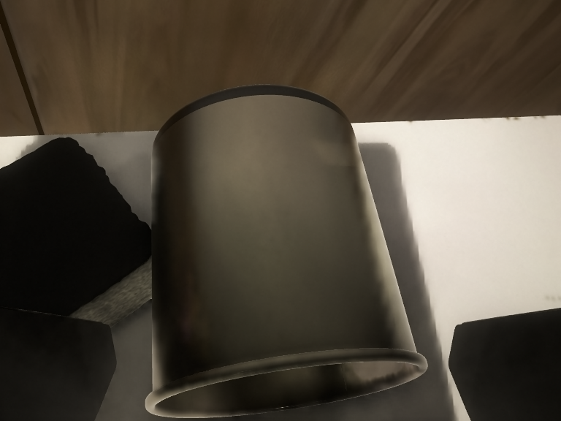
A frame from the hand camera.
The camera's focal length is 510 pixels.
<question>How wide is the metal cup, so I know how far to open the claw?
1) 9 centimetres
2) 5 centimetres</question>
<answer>2</answer>
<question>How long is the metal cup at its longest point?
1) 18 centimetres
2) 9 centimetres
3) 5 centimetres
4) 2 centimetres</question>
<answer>2</answer>
